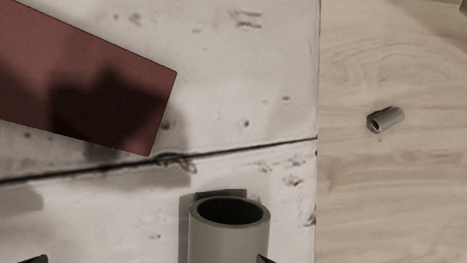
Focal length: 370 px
How far do the arm's fingertips sit from the dark red block seen at (x=8, y=44)?
8.5 cm, roughly.
How far do the arm's fingertips sit from point (x=110, y=71)?
6.9 cm, roughly.
